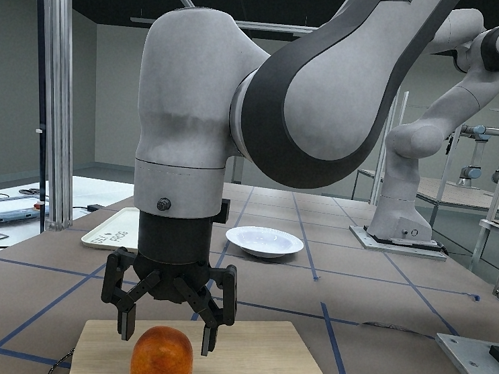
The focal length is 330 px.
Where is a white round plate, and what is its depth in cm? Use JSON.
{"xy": [268, 242], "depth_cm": 99.5}
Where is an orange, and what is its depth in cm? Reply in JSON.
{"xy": [159, 368], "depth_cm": 34.9}
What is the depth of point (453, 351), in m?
0.540
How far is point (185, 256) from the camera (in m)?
0.314
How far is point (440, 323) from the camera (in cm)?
65.7
